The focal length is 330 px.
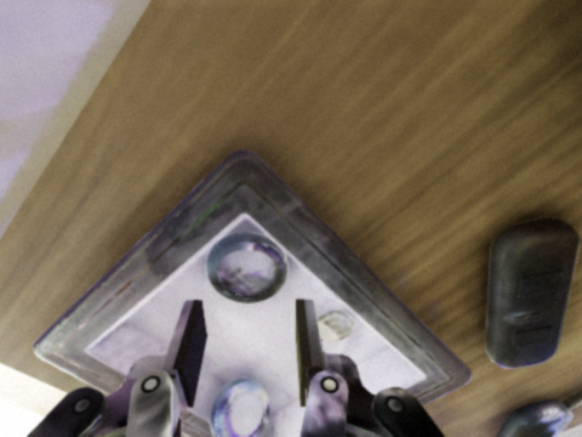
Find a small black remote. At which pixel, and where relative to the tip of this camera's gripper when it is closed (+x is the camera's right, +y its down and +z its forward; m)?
[542,255], offset (0.128, -0.026, 0.002)

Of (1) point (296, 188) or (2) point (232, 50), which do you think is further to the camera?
(1) point (296, 188)

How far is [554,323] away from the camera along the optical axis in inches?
6.68

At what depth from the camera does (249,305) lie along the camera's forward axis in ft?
0.544

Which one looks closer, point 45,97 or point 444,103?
point 45,97

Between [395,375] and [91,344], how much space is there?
0.152 metres

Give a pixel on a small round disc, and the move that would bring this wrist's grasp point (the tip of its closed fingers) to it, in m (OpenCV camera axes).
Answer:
[334,327], offset (0.041, 0.015, 0.026)

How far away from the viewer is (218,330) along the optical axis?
17.3cm

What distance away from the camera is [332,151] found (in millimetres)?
135

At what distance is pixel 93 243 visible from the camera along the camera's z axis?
5.85 inches

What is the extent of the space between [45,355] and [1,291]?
0.147ft

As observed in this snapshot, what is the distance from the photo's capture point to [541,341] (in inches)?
6.88

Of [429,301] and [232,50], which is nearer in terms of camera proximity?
[232,50]

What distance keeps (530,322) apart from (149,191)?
7.60 inches

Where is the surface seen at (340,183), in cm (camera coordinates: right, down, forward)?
(2.1, -1.5, 14.2)

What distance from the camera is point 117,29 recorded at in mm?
102

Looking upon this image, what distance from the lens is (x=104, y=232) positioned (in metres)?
0.146

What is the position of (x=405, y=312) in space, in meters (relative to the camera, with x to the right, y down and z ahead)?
(0.049, 0.041, 0.144)

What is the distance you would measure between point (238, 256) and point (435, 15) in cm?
11.5
